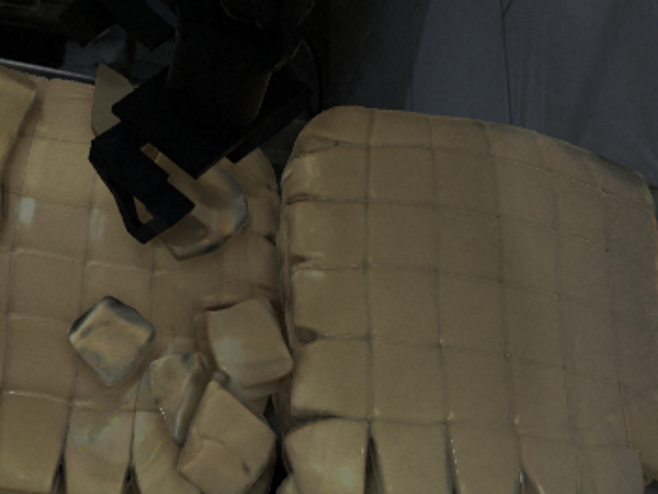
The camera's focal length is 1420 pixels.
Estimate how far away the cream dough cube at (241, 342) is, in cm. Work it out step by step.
Physical size: about 5.7 cm
Endpoints: (231, 305), (257, 396)
Size in pixels = sqrt((257 - 231)^2 + (396 - 305)^2) = 95 px
Distance from the camera = focal length * physical size / size in pixels = 1420 * 5.7 / 95 = 85.2 cm
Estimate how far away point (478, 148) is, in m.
0.975
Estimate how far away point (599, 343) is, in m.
0.901
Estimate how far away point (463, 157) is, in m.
0.964
